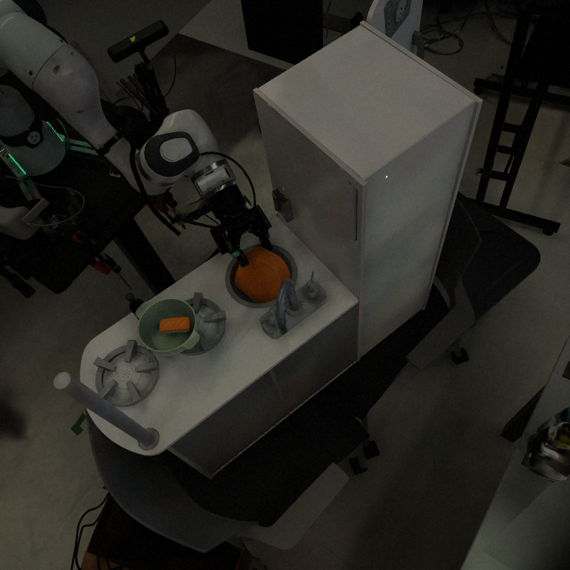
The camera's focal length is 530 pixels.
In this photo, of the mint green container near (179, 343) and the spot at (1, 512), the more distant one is the spot at (1, 512).
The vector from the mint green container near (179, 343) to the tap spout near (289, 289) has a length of 26.9 cm.
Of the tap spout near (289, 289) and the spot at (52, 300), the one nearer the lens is the tap spout near (289, 289).
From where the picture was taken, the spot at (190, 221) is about 104.8 cm away.
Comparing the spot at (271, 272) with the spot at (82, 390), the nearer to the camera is the spot at (82, 390).
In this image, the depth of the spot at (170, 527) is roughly 106.4 cm.
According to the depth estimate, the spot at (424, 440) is 181.5 cm from the camera.
